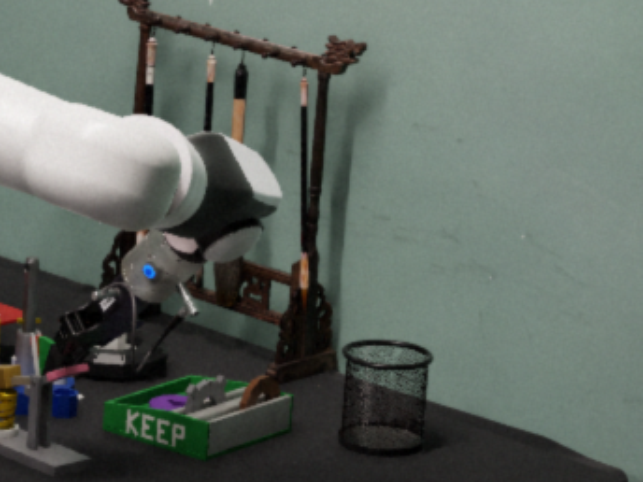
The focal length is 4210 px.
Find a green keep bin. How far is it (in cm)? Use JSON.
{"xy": [146, 426], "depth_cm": 415.3}
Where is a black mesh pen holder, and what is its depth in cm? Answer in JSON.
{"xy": [400, 436], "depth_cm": 420.7}
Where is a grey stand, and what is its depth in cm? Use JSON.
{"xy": [53, 456], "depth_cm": 406.6}
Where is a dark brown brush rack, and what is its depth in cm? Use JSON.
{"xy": [292, 363], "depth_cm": 437.9}
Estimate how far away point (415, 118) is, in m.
4.312
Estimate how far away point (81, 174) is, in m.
3.471
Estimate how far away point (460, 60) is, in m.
4.257
